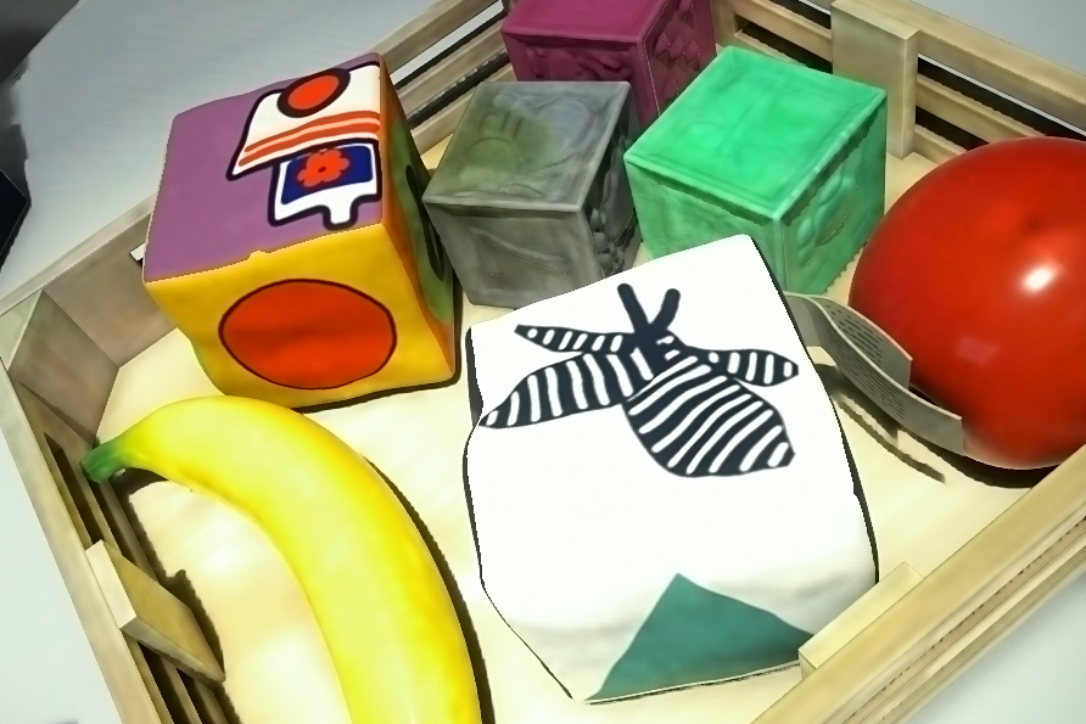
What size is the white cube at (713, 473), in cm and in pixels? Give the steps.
Actual size ≈ 10.1 cm
Edges: (650, 260), (771, 670)
Size in pixels = √((771 - 650)² + (670 - 260)²) = 427 px
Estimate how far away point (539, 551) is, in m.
0.209
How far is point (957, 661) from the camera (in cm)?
24.1
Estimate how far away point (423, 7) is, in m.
0.484
